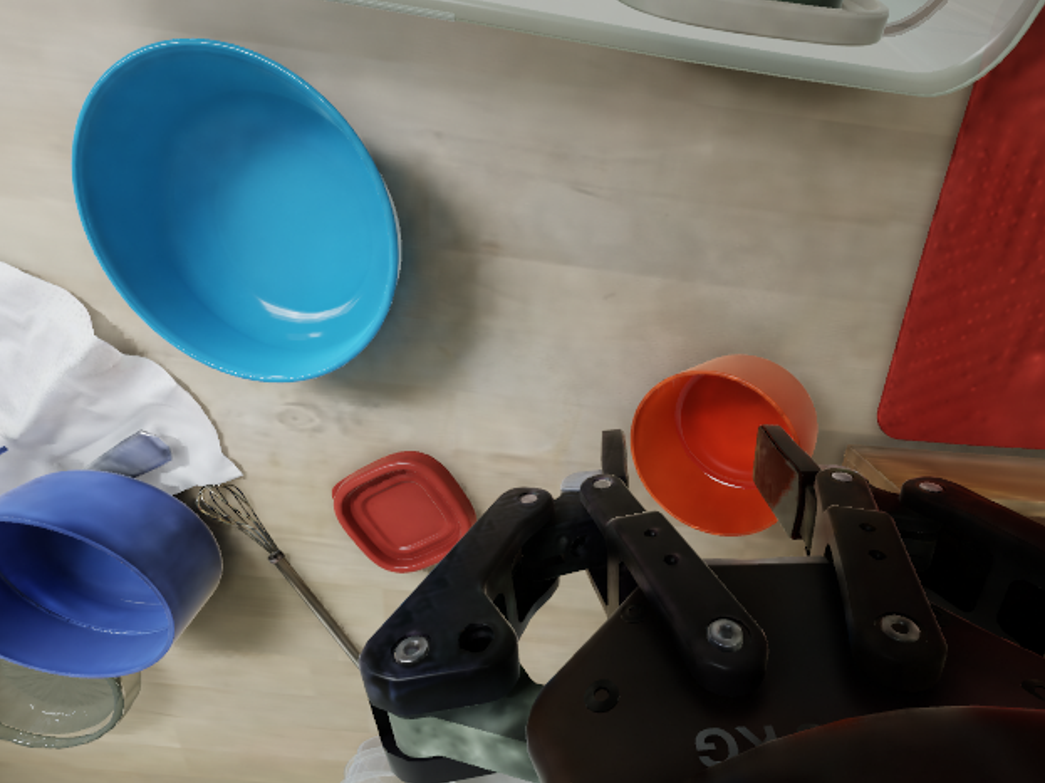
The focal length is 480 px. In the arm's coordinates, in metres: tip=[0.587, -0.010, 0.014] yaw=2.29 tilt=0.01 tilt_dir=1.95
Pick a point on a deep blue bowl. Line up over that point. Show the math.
Deep blue bowl: at (51, 580)
Going straight down, the gripper lands at: (664, 398)
Error right in the image ≈ -0.343 m
Error up in the image ≈ -0.102 m
Image right, in the arm's axes = (cos(yaw), sin(yaw)) = (cos(2.29), sin(2.29)) = (-0.659, 0.752)
Image up, in the arm's axes = (-sin(yaw), cos(yaw)) = (-0.752, -0.659)
Move = error right × image right + error up × image up = -0.343 × (-0.659, 0.752) + (-0.102) × (-0.752, -0.659) = (0.303, -0.191) m
Goal = tip + move = (0.587, -0.010) + (0.303, -0.191) = (0.890, -0.201) m
Length of the move = √(0.303² + (-0.191)²) = 0.358 m
Lined up already (within 0.02 m)? 0.358 ≥ 0.02, so no
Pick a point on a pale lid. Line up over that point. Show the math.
Pale lid: at (661, 0)
Going straight down, the gripper lands at: (664, 398)
Error right in the image ≈ -0.005 m
Error up in the image ≈ 0.144 m
Image right, in the arm's axes = (cos(yaw), sin(yaw)) = (cos(2.29), sin(2.29)) = (-0.659, 0.752)
Image up, in the arm's axes = (-sin(yaw), cos(yaw)) = (-0.752, -0.659)
Move = error right × image right + error up × image up = -0.005 × (-0.659, 0.752) + 0.144 × (-0.752, -0.659) = (-0.105, -0.099) m
Goal = tip + move = (0.587, -0.010) + (-0.105, -0.099) = (0.482, -0.109) m
Length of the move = √((-0.105)² + (-0.099)²) = 0.144 m
Lined up already (within 0.02 m)? 0.144 ≥ 0.02, so no
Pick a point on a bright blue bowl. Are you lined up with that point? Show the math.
Bright blue bowl: at (242, 183)
Going straight down, the gripper lands at: (664, 398)
Error right in the image ≈ -0.179 m
Error up in the image ≈ 0.094 m
Image right, in the arm's axes = (cos(yaw), sin(yaw)) = (cos(2.29), sin(2.29)) = (-0.659, 0.752)
Image up, in the arm's axes = (-sin(yaw), cos(yaw)) = (-0.752, -0.659)
Move = error right × image right + error up × image up = -0.179 × (-0.659, 0.752) + 0.094 × (-0.752, -0.659) = (0.047, -0.197) m
Goal = tip + move = (0.587, -0.010) + (0.047, -0.197) = (0.634, -0.207) m
Length of the move = √(0.047² + (-0.197)²) = 0.203 m
Lined up (within 0.02 m)? 0.203 ≥ 0.02, so no
